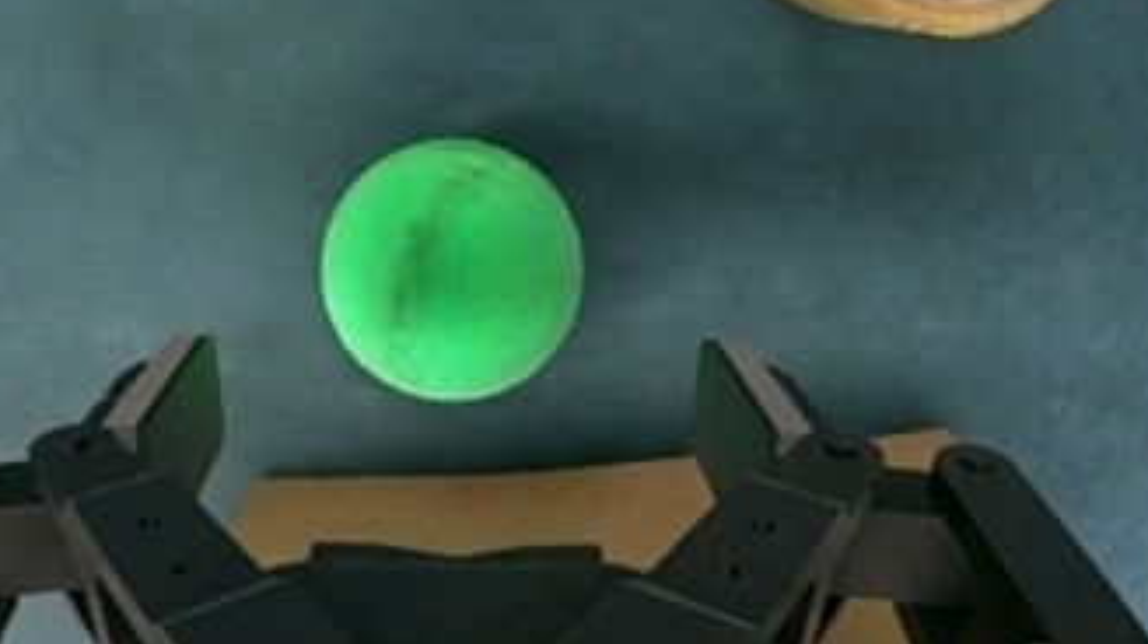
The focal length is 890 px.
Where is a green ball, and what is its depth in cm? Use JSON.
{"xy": [442, 253], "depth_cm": 18.6}
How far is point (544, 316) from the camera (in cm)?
19.6
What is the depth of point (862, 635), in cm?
17.6
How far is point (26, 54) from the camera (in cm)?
22.9
